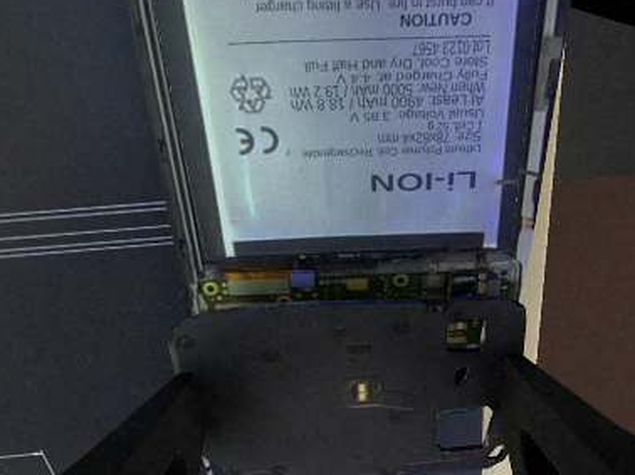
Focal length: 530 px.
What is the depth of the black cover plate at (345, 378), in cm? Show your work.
Actual size: about 6.1 cm
Opposite edges: (198, 396), (502, 386)
Apparent size = sqrt((502 - 198)^2 + (396 - 386)^2) = 304 px
Depth = focal length * actual size / apparent size = 530 * 6.1 / 304 = 10.6 cm
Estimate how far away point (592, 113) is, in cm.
63.1
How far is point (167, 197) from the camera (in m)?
0.102
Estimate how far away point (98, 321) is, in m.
0.123
